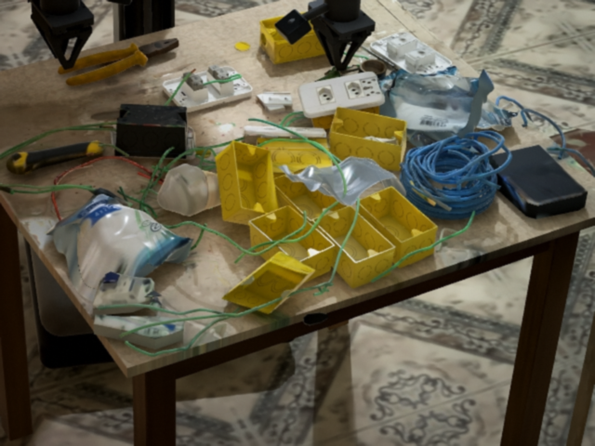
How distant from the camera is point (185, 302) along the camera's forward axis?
2.232 meters

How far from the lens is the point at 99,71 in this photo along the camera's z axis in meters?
2.611

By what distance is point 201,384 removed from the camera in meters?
3.161

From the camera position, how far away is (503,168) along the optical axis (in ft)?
7.748

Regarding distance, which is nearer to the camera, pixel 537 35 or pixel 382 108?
pixel 382 108

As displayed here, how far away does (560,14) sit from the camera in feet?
13.904

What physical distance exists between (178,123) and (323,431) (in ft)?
2.801

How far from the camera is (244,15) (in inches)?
109.75

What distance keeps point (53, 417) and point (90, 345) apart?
149 mm

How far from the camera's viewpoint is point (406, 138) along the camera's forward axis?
251.4cm

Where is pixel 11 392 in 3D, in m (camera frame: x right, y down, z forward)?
(-0.502, 0.298, 2.949)

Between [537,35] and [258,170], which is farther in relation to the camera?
[537,35]

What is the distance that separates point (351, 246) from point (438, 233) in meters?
0.129

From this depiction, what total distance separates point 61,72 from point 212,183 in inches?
16.15

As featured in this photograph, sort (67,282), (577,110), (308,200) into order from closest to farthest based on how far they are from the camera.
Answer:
1. (67,282)
2. (308,200)
3. (577,110)

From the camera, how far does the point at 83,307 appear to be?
2216 mm

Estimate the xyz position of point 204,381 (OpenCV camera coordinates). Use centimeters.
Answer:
(-17.6, 29.9, 316.7)
